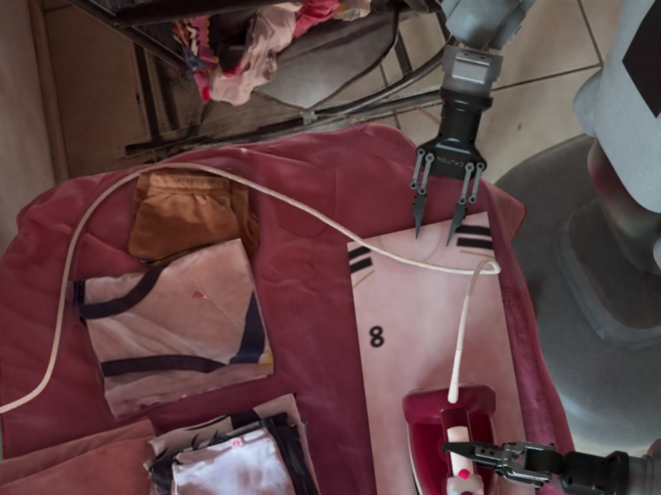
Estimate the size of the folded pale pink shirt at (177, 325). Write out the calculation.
True span ≈ 22.1 cm
Endpoints: (93, 351), (259, 301)
Span in the image = √((259 − 93)² + (351 − 301)²) = 173 px
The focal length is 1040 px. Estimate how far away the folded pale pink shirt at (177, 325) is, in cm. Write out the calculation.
Distance from the camera = focal length × true span ÷ span in the image = 1040 × 22.1 ÷ 173 = 132.9 cm
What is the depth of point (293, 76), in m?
1.83
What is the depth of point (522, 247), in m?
1.80
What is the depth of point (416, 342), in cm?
131.5
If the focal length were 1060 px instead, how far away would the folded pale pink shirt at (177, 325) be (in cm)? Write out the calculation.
Distance from the camera = focal length × true span ÷ span in the image = 1060 × 22.1 ÷ 173 = 135.4 cm
